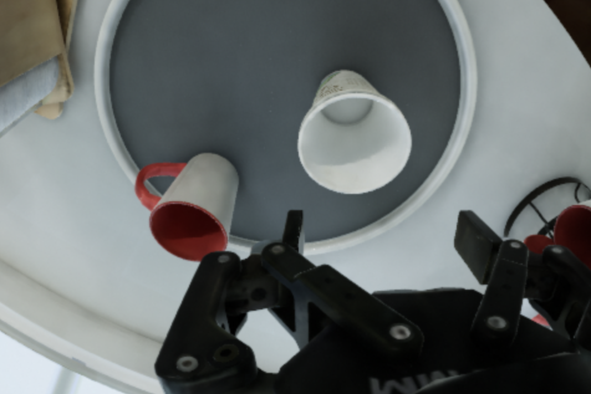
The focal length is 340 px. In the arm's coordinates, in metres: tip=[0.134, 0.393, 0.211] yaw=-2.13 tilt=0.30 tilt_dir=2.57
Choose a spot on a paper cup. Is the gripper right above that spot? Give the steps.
Paper cup: at (373, 139)
Where the gripper would land: (348, 89)
Error right in the picture ≈ 0.022 m
Error up in the picture ≈ -0.036 m
Picture right, in the arm's axes = (cos(yaw), sin(yaw)) = (cos(-2.13), sin(-2.13)) = (-0.531, -0.848)
Picture up, in the arm's axes = (-sin(yaw), cos(yaw)) = (0.848, -0.531)
Move = error right × picture right + error up × picture up = 0.022 × (-0.531, -0.848) + (-0.036) × (0.848, -0.531) = (-0.042, 0.000) m
New position = tip + move = (0.134, 0.393) + (-0.042, 0.000) = (0.092, 0.393) m
Distance to move = √((-0.042)² + 0.000²) = 0.042 m
Lined up (within 0.02 m)? 0.042 ≥ 0.02, so no
